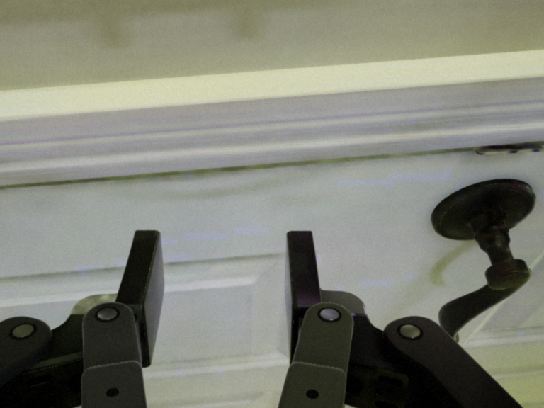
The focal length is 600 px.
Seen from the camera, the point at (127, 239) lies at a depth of 378mm.
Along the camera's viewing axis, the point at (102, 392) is 114mm out.
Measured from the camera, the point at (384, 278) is 469mm away.
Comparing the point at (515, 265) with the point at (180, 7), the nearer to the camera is the point at (180, 7).
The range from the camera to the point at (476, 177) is 364mm.
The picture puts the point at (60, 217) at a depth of 349mm.
